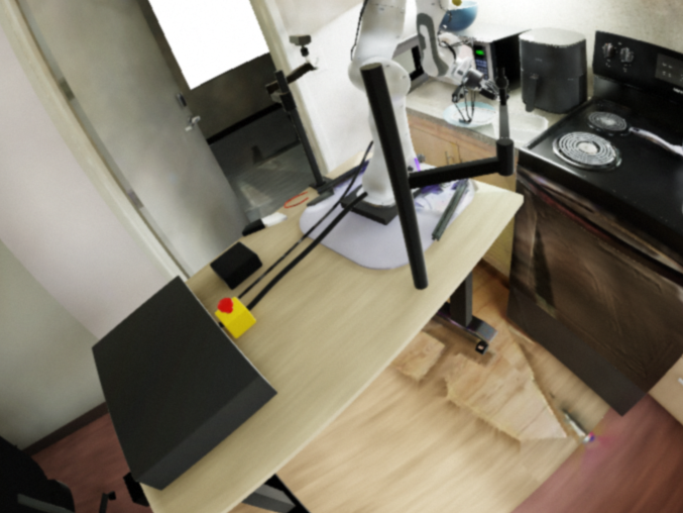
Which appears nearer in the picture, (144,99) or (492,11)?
(492,11)

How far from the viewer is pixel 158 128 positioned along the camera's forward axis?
5.614 ft

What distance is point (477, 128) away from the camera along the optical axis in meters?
1.24

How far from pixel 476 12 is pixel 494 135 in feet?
2.14

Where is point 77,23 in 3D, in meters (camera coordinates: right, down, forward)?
(-1.205, -1.058, 1.062)

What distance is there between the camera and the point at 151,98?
1.66 m

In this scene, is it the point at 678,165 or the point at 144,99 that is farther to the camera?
the point at 144,99

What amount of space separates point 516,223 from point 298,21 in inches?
46.23

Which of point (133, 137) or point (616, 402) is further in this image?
point (133, 137)

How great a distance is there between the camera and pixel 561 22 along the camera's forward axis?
3.568ft

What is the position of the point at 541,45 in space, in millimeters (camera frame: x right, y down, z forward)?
(745, -767, 1014)

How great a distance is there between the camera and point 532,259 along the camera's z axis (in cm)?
118.6

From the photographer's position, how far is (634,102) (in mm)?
929

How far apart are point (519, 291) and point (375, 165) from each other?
86.8 cm

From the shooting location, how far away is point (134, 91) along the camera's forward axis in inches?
59.45

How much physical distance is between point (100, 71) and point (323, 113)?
1.11 meters

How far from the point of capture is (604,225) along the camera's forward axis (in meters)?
0.81
